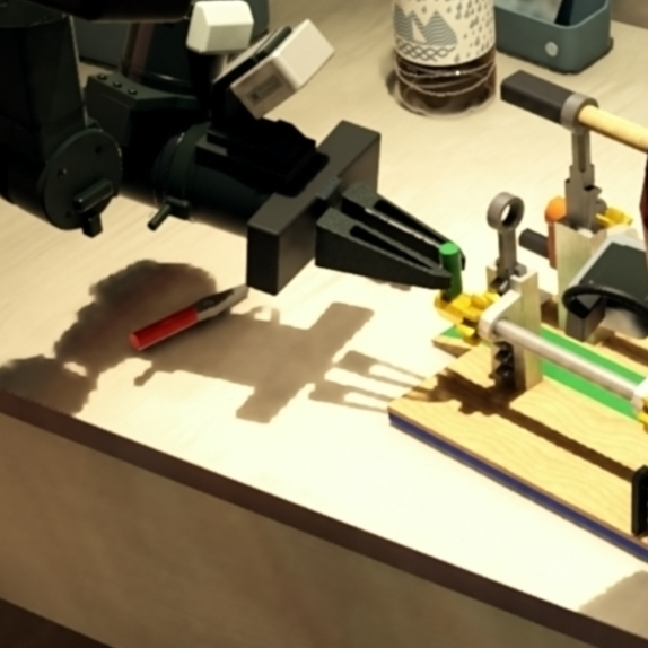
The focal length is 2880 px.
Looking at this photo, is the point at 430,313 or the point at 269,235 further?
the point at 430,313

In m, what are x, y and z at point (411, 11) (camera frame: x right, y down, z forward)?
(0.054, -0.194, 1.787)

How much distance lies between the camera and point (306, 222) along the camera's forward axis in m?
1.535

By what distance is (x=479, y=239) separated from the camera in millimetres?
1710

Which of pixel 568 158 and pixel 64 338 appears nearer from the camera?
pixel 64 338

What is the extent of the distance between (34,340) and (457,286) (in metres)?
0.275

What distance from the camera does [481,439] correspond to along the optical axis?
5.012ft

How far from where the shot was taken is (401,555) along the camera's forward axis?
1486 mm

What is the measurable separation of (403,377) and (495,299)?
3.90 inches

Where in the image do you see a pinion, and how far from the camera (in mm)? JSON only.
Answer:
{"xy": [457, 307], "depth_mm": 1528}

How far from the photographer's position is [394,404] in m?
1.560

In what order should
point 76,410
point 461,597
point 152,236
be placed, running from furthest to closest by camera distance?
point 152,236
point 76,410
point 461,597

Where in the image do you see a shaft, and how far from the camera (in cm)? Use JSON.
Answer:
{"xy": [519, 340], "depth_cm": 150.6}

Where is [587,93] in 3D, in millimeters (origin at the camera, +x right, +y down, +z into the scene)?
(168, -147, 1840)

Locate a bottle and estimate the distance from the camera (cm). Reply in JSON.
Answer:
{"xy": [426, 58], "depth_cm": 180.1}

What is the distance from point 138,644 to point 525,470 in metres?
0.300

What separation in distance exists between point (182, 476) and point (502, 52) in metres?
0.463

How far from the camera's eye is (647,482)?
4.730 ft

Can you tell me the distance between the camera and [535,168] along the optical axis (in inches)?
69.71

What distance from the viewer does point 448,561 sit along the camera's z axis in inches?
57.72
